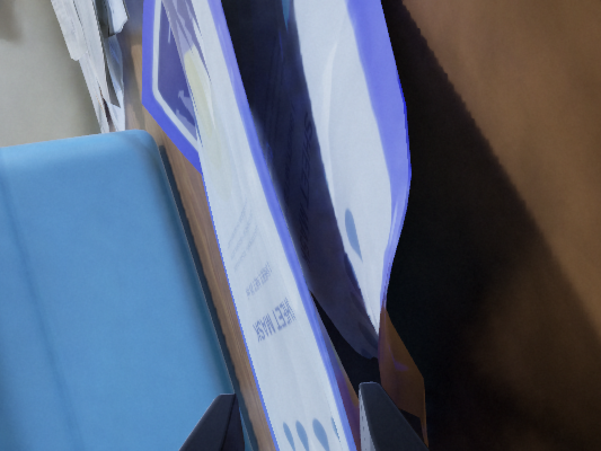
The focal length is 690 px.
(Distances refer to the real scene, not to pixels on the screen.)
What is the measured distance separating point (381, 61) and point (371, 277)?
3.3 cm

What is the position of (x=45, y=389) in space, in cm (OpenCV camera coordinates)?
(-11.0, 7.1, 29.9)

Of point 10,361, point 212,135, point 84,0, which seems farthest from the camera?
point 84,0

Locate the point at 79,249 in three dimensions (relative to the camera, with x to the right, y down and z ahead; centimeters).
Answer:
(-10.1, 1.1, 31.8)

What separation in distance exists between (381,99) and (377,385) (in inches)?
1.67

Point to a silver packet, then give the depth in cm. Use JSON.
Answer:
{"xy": [73, 28], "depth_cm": 42.1}

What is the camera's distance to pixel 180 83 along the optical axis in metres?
0.218

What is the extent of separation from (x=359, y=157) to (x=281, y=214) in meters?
0.024

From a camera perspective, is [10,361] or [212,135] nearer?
[212,135]

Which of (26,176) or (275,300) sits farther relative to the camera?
(26,176)

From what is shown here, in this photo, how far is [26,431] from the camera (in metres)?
0.293

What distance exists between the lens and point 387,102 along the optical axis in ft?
0.299

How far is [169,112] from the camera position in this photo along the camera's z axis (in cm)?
23.7

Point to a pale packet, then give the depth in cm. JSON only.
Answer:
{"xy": [100, 73], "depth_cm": 38.4}

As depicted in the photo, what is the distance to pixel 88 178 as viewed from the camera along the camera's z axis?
326 millimetres

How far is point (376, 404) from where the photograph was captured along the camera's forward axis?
97 millimetres

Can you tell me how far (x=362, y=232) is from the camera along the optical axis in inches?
4.20

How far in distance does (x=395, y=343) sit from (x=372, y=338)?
0.98 inches

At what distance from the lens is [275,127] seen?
161mm
